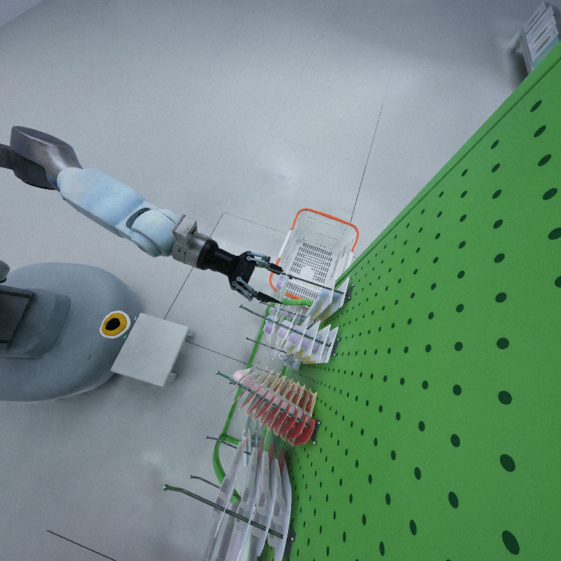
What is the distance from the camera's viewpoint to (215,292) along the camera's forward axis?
117.2cm

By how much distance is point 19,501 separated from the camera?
808 millimetres

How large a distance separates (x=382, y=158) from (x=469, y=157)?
1.820 metres

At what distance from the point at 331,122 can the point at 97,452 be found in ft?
8.311

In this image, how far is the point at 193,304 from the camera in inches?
44.75

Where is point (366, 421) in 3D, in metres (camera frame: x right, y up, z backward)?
(0.080, -0.131, -0.194)

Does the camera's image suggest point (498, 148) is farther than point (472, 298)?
Yes

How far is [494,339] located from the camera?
108mm

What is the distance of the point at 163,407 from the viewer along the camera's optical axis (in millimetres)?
958

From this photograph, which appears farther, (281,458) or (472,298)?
(281,458)

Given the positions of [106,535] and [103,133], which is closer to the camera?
[106,535]

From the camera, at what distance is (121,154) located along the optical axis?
146.5cm

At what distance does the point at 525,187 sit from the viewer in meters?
0.122

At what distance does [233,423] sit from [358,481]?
0.968 metres

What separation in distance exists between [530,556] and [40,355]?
1.202m

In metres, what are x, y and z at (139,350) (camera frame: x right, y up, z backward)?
(-0.587, -0.294, -0.867)

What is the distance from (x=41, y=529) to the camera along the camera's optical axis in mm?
785
